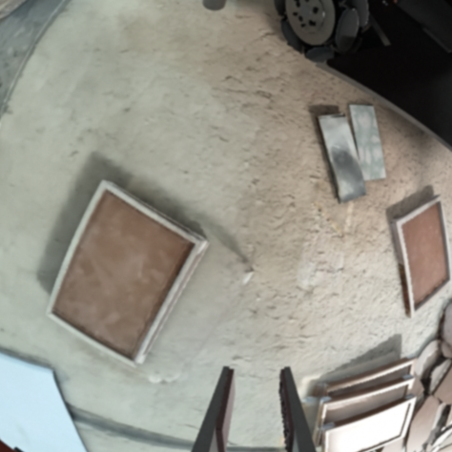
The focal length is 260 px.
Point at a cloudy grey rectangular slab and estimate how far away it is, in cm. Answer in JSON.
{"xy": [337, 154], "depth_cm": 33.7}
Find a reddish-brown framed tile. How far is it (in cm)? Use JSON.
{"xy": [417, 270], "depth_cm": 38.4}
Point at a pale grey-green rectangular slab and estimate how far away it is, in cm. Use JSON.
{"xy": [365, 128], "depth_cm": 36.2}
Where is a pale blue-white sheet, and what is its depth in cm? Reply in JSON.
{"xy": [32, 385], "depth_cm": 20.6}
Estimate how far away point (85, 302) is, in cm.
23.6
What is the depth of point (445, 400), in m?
0.367
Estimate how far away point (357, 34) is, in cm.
23.3
